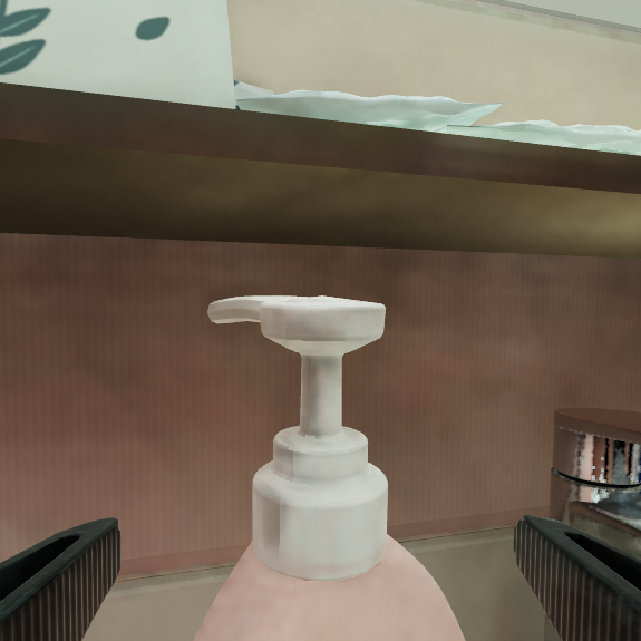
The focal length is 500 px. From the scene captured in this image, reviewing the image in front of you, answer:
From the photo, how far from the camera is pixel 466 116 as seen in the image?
200 millimetres

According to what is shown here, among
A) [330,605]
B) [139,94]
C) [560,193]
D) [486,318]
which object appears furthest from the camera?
[486,318]

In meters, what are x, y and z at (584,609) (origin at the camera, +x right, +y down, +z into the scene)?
(0.037, 0.041, 0.071)

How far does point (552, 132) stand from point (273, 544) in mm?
190

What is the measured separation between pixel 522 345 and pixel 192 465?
20.0 centimetres

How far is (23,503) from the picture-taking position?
8.82 inches

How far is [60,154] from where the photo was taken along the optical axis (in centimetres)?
14.0

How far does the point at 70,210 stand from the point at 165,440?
0.114 meters

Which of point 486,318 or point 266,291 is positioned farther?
point 486,318

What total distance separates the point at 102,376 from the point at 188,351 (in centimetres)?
4.1

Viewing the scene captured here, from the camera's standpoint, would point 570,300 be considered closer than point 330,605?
No

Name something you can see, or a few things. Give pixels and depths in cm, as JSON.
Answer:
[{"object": "faucet", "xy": [591, 443], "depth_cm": 21.9}]

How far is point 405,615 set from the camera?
126 millimetres

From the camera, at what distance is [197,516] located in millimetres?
247

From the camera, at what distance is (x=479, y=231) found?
243 millimetres

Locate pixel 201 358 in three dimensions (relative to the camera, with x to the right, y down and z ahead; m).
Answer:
(-0.059, 0.019, 0.246)

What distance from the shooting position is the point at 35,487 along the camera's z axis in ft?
0.739

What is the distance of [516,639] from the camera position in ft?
0.951
